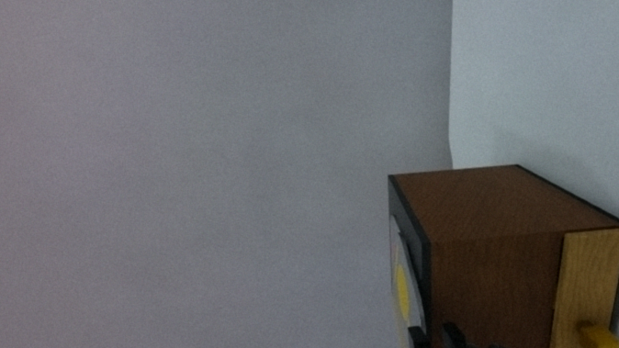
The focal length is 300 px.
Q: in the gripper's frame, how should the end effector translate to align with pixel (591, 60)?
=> right 12.4 cm, up 17.3 cm
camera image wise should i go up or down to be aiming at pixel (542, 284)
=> up
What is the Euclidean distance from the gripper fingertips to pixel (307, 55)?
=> 38.7 cm
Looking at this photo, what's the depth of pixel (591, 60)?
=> 21.1 cm
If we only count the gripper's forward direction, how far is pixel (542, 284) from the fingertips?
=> 2.3 cm
